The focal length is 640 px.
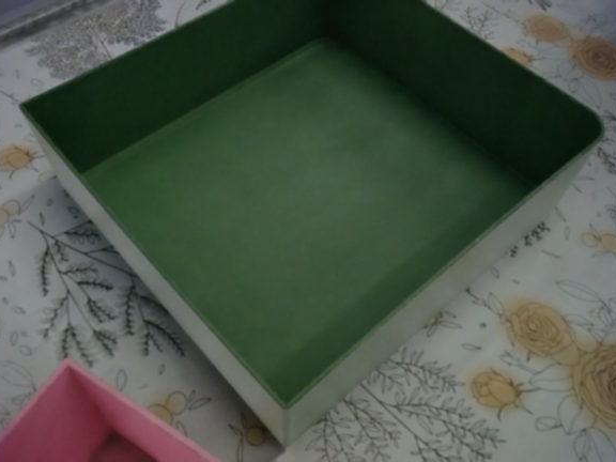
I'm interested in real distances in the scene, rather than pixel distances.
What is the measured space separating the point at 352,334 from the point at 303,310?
0.083ft

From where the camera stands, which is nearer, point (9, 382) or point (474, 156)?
point (9, 382)

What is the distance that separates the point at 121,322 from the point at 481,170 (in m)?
0.204

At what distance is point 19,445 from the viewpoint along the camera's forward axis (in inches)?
7.91

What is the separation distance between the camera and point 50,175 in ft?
1.112

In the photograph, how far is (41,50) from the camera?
0.393 metres

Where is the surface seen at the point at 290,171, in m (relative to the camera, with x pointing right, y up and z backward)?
(-0.010, 0.032, -0.343)

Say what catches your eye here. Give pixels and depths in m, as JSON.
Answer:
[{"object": "green box", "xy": [292, 178], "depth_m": 0.341}]

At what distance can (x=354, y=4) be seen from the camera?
1.234 feet

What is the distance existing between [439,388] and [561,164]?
13.1 centimetres

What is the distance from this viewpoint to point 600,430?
273 millimetres

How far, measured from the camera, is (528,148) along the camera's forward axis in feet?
1.095

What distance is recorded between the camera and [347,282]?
1.004ft

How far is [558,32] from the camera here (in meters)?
0.419

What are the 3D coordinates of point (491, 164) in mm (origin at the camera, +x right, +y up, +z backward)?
(101, 37, -351)

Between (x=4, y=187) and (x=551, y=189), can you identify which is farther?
(x=4, y=187)

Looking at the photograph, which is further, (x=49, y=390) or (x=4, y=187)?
(x=4, y=187)

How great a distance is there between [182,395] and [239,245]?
7.9 centimetres
